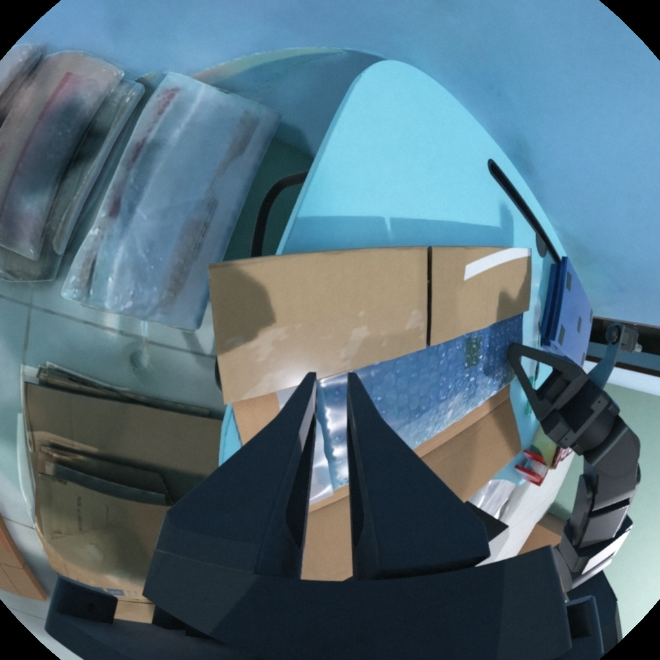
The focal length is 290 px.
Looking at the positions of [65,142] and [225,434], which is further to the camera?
[65,142]

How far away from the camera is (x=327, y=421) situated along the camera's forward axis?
0.161m

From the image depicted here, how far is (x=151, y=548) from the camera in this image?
0.282 meters

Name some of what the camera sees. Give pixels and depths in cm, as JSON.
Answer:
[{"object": "brown cardboard packaging", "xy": [291, 312], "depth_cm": 13.4}, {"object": "wrapped parcel", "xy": [213, 151], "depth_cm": 24.3}]

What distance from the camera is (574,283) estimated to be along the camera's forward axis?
12.63 inches

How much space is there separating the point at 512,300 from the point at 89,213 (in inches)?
19.67

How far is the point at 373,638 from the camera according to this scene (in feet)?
0.082

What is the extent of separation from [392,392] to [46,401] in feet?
1.374

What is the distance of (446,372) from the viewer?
0.206 m

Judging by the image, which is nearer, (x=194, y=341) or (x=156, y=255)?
(x=156, y=255)

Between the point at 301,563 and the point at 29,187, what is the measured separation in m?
0.422

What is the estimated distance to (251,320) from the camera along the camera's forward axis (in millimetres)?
125

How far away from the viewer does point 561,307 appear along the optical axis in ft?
0.963

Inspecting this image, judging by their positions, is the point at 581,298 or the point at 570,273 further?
the point at 581,298

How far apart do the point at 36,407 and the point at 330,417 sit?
1.313 feet

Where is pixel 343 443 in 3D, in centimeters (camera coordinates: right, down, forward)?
(0.8, 6.9, 16.9)

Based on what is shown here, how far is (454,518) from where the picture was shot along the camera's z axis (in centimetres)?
4.0

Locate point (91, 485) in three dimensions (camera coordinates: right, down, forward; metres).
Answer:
(-0.322, 0.209, 0.263)
